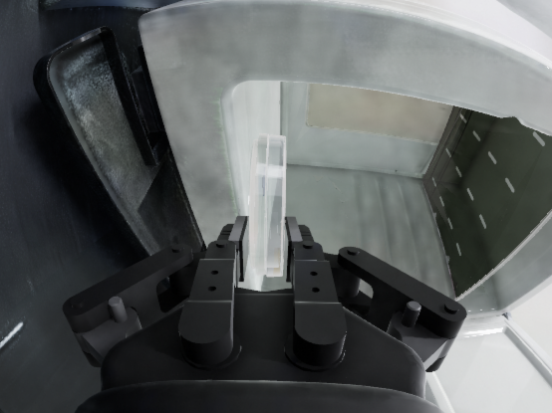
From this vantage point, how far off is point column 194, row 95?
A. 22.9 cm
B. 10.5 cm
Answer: B
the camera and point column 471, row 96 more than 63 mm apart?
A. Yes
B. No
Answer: A
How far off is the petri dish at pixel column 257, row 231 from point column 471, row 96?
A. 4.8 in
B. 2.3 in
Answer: A
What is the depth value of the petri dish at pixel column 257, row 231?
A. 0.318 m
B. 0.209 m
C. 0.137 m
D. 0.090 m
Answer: C
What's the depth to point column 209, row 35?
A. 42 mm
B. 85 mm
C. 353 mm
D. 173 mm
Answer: B
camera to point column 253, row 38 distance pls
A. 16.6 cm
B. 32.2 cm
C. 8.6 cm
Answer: C
